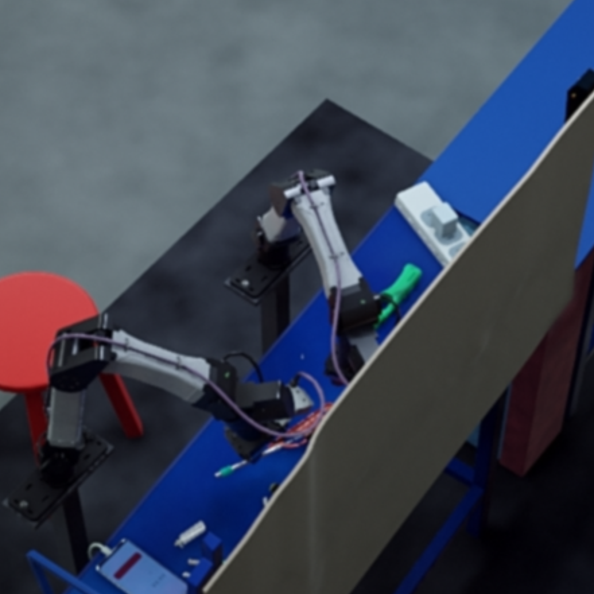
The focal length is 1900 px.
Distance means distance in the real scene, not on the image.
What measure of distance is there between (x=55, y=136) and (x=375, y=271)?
57.88 inches

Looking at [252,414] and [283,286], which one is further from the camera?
[283,286]

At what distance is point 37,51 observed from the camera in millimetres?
5091

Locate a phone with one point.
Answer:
(140, 574)

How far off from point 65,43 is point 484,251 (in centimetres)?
232.7

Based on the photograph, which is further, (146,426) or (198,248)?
(198,248)

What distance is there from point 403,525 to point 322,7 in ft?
5.330

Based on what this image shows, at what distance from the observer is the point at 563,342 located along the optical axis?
156.70 inches

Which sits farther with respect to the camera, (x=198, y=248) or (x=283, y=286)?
(x=198, y=248)

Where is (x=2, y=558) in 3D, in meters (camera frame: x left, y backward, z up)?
(0.646, -4.195, -0.573)

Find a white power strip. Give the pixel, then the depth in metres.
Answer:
(437, 237), 3.727 metres

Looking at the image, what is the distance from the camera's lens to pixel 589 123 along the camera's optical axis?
10.542ft

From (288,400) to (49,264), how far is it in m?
1.592

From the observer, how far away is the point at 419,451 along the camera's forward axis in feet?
10.875

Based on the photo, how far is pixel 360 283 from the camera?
3.240 meters

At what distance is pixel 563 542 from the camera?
4.205 metres

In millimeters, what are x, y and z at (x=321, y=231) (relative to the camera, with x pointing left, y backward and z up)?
(-42, -3260, 114)

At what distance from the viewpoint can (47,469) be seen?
3.347 m

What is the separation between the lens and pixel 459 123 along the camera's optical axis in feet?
16.200
